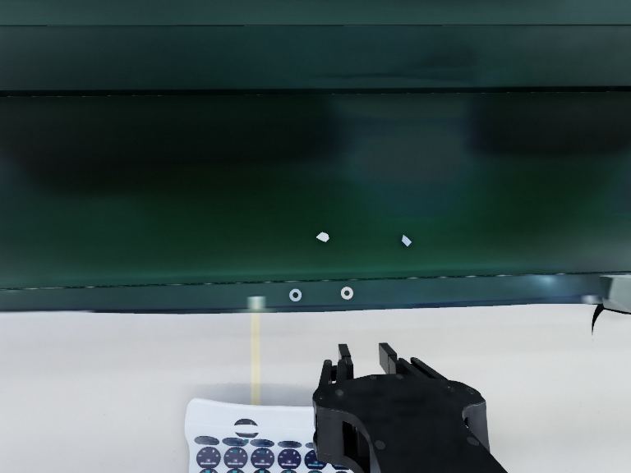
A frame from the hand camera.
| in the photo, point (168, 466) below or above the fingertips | Below |
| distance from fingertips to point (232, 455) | 187 mm |
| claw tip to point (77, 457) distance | 328 mm |
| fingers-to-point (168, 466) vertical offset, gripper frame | Down by 141 mm |
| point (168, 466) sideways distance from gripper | Left by 197 mm |
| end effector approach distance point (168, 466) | 62 mm |
